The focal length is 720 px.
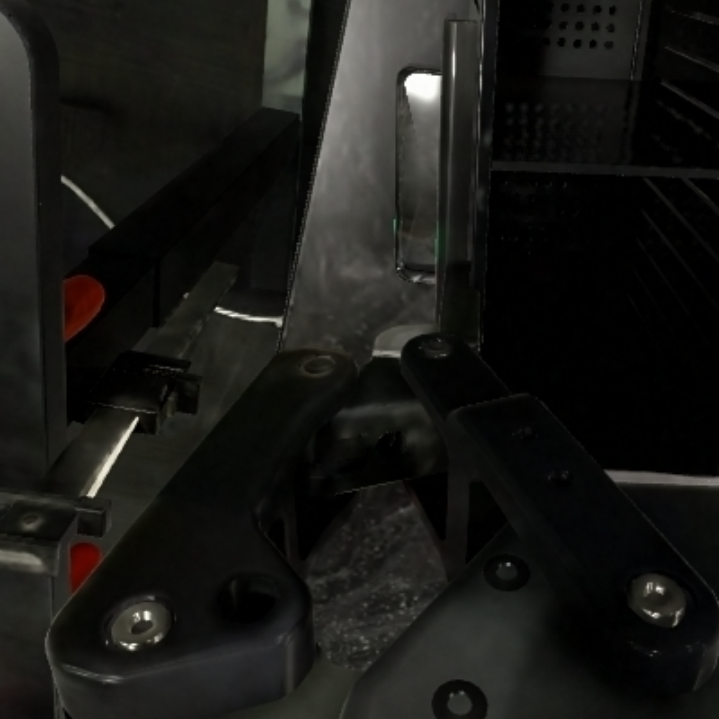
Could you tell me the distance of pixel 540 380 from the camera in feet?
0.64

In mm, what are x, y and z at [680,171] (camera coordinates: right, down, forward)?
(60, -35, 124)

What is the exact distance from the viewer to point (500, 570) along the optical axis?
0.272 ft

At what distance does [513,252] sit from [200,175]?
0.66 metres

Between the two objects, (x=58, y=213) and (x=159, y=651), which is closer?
(x=159, y=651)

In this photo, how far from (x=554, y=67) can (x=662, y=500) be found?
16.3 cm

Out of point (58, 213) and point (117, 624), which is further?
point (58, 213)

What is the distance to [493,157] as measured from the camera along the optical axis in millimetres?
130

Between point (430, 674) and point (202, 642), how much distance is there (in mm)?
21

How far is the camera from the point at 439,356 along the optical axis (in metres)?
0.12

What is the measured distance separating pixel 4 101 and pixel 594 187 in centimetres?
20.4

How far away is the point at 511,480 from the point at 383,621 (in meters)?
0.33

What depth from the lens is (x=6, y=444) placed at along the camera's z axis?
34.1 centimetres

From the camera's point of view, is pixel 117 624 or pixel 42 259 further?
pixel 42 259

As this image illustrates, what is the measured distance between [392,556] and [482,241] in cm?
25.9

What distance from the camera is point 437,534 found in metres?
0.11

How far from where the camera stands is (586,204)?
23.0 cm

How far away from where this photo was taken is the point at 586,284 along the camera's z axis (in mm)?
244

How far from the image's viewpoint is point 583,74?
208 mm

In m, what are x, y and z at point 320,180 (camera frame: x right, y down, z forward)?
(-0.014, -0.069, 0.273)

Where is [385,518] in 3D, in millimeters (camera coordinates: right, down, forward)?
(15, 72, 356)
